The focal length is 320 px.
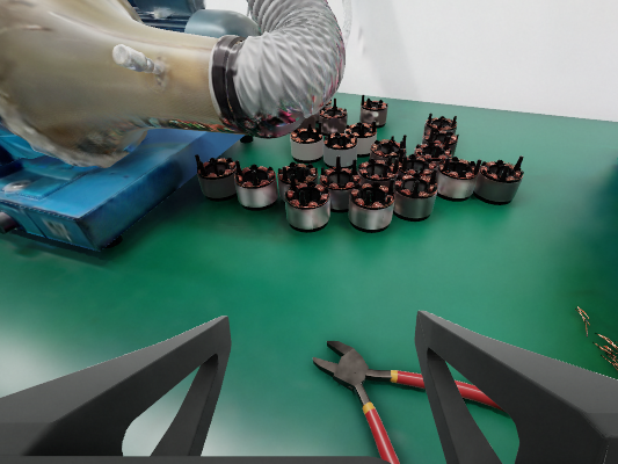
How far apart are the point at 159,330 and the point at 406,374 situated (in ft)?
0.636

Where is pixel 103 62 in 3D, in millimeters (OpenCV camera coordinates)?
(-168, -140, 275)

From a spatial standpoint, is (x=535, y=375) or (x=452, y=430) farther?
(x=452, y=430)

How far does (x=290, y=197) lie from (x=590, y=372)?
0.307 metres

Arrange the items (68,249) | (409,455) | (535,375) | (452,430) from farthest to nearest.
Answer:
(68,249) > (409,455) > (452,430) > (535,375)

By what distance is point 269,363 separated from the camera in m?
0.238

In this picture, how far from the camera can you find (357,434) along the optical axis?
198mm

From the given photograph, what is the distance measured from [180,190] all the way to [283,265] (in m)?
0.203

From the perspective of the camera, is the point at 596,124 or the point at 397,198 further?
the point at 596,124

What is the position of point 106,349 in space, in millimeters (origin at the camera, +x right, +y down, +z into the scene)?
(-154, 90, 254)

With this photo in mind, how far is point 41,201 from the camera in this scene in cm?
31.6

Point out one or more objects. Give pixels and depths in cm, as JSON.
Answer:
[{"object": "copper wound stator", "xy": [255, 183], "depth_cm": 36.3}, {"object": "beige flared funnel", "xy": [78, 78], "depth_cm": 27.9}, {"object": "red handled wire cutters", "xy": [356, 375], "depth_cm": 21.7}]

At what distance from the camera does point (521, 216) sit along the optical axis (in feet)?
1.179

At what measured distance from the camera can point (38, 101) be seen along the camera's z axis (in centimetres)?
28.1

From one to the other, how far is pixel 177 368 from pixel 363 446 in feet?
0.519

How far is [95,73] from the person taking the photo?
0.910 ft

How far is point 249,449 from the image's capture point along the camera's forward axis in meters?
0.196

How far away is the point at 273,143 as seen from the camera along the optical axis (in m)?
0.537
